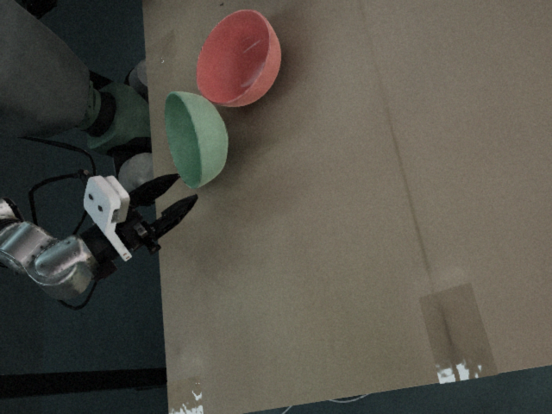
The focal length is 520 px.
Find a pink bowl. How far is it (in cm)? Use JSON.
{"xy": [245, 72], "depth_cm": 74.7}
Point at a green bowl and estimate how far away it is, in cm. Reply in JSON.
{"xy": [188, 146], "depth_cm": 77.1}
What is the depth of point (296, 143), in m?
0.669
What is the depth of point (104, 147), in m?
1.044
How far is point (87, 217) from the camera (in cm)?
230.3
